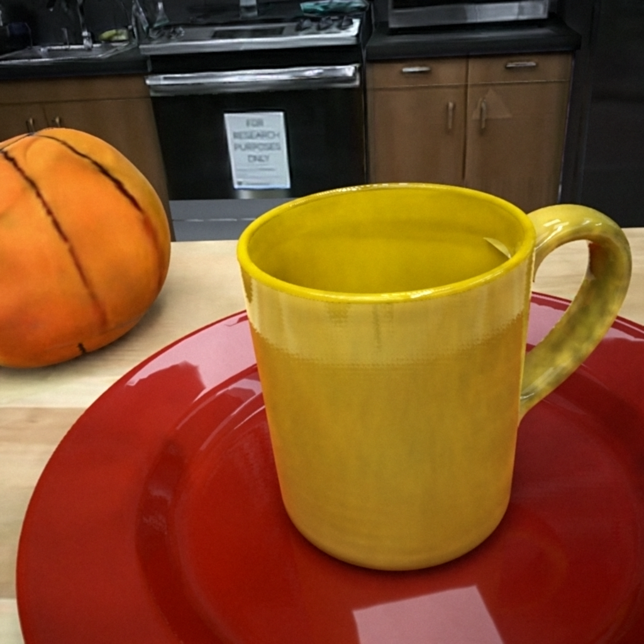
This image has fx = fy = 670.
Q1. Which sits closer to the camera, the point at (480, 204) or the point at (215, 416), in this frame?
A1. The point at (480, 204)

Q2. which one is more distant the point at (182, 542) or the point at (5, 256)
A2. The point at (5, 256)

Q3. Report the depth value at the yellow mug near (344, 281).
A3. 24.6 cm

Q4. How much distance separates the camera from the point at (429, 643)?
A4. 19.4 cm

